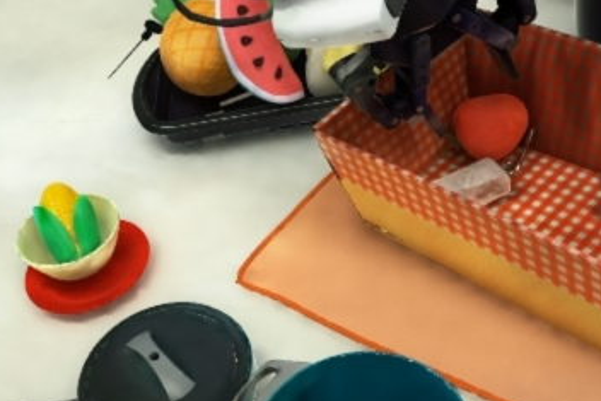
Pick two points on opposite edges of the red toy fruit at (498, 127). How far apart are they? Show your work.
Physical size ≈ 5.3 cm
Edge pixels: (454, 127), (527, 127)
Size in pixels = 527 - 454 = 73 px
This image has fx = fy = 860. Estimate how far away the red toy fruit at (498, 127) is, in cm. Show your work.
Distance from the camera = focal length * physical size / size in pixels = 860 * 5.3 / 73 = 62.4 cm
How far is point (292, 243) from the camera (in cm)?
64.8
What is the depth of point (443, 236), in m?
0.567
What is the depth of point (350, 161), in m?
0.578
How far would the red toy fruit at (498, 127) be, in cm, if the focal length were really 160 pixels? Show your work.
Distance from the camera = focal length * physical size / size in pixels = 160 * 5.3 / 73 = 11.6 cm
